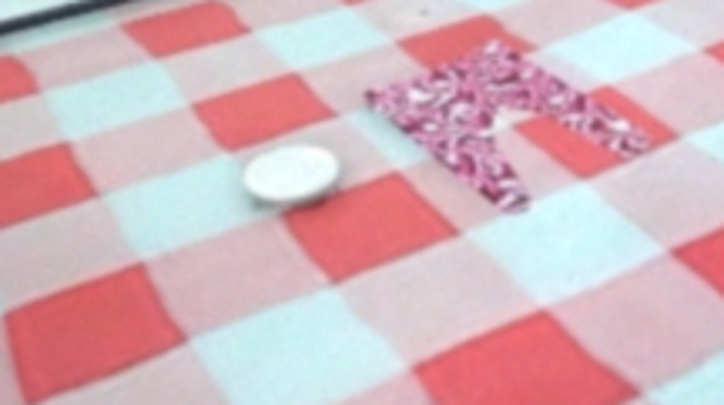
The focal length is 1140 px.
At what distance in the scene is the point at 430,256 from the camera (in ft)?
1.037

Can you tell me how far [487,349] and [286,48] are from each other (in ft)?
0.614

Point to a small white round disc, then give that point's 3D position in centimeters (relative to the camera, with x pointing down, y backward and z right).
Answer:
[293,165], at (-1.1, -34.9, -2.0)

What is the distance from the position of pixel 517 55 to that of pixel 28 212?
0.168 m

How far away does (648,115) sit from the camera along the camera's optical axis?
1.181 ft

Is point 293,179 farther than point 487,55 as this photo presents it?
No

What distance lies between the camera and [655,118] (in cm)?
35.8

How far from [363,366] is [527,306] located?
46 millimetres

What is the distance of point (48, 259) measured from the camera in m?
0.337

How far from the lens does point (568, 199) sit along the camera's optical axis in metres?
0.329

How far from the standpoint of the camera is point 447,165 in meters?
0.349

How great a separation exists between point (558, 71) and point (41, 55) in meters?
0.198

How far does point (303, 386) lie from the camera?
280 mm

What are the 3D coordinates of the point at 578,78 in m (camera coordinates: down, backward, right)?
(-0.042, -0.384, 0.074)

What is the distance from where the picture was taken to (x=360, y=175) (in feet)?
1.161

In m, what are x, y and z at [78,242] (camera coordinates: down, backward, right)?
(0.011, -0.342, -0.081)
